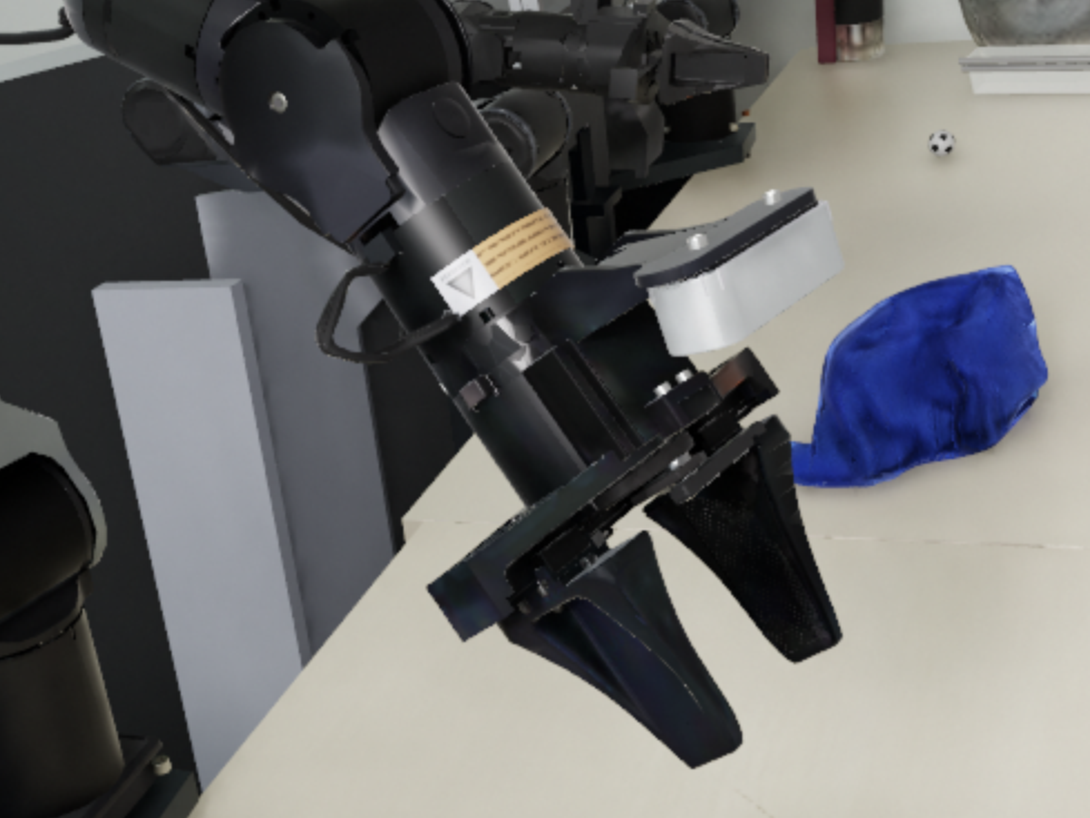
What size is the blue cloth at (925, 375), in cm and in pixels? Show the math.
Real size ~ 14.9 cm
Edges: (818, 409), (1038, 340)
Apparent size = sqrt((1038 - 818)**2 + (409 - 340)**2) = 231 px
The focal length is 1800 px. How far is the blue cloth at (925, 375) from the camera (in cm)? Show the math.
Depth = focal length * real size / apparent size = 1800 * 14.9 / 231 = 116.1 cm
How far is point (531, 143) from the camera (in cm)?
131.6
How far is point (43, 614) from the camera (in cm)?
78.1
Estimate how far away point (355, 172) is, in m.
0.530
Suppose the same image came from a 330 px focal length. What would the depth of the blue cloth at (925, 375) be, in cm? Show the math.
Depth = focal length * real size / apparent size = 330 * 14.9 / 231 = 21.3 cm
